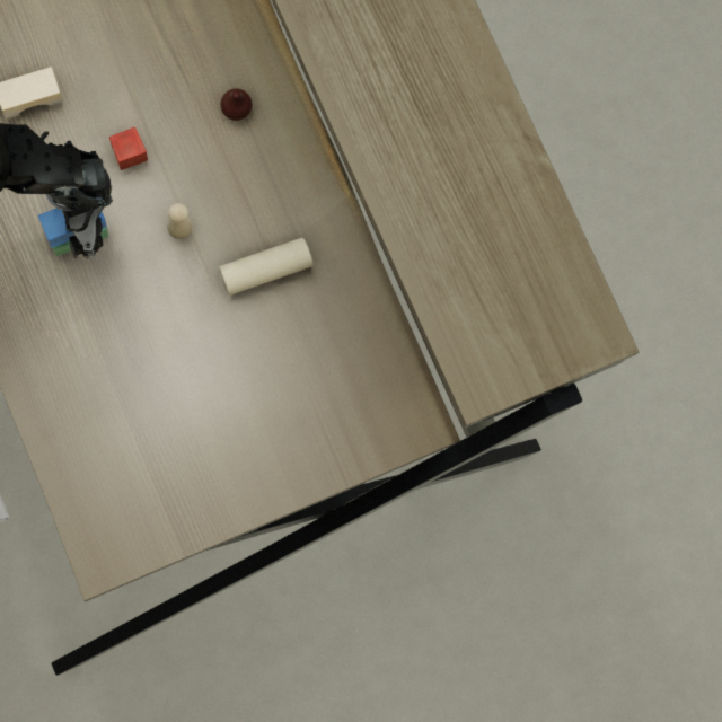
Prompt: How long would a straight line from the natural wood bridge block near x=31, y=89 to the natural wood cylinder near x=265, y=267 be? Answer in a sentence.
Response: The straight-line distance between the natural wood bridge block near x=31, y=89 and the natural wood cylinder near x=265, y=267 is 0.30 metres.

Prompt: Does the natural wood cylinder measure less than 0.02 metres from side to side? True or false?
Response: false

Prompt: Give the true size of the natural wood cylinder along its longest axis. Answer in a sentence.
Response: A ruler laid along the natural wood cylinder would read about 0.09 metres.

